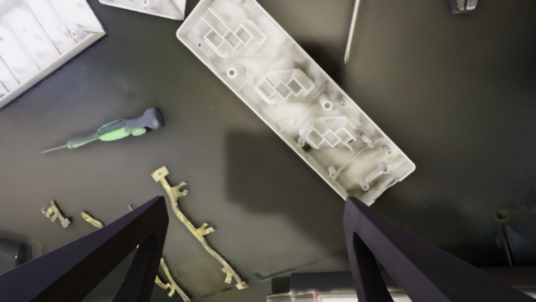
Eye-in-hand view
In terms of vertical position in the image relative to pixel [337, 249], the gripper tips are further up.
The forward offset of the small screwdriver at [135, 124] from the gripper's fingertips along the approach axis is 14.2 cm.
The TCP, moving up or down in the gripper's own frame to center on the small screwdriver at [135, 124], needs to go 2.9 cm down.
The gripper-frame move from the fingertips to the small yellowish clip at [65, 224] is 20.4 cm left, 14.1 cm down and 13.5 cm forward.
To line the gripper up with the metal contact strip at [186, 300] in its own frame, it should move 8.1 cm left and 21.5 cm down.
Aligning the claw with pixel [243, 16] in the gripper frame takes 1.4 cm left and 5.5 cm up.
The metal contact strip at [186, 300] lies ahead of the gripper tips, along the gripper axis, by 10.0 cm.
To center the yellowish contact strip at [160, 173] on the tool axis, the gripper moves 9.6 cm left and 7.8 cm down.
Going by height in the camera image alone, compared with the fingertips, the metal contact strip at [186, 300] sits lower.
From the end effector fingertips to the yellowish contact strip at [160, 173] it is 18.5 cm.
